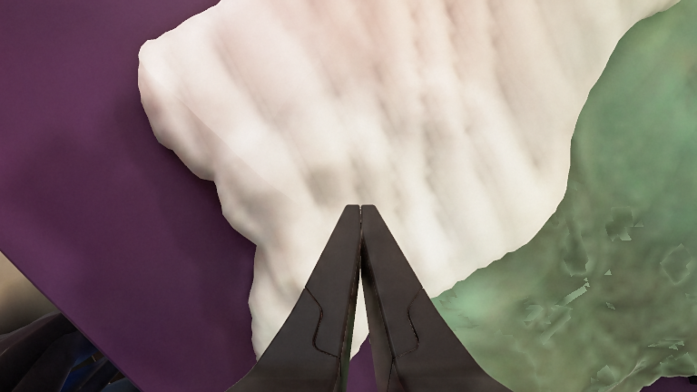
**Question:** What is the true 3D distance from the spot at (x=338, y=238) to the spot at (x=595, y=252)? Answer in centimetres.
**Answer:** 24.6

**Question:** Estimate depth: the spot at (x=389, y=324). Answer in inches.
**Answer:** 3.4

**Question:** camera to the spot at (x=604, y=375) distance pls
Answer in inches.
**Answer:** 11.5

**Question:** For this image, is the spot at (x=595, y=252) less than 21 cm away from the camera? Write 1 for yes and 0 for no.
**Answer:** 0

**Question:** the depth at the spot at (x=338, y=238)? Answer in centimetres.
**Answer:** 10.8

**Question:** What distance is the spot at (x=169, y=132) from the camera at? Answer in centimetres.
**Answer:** 26.4

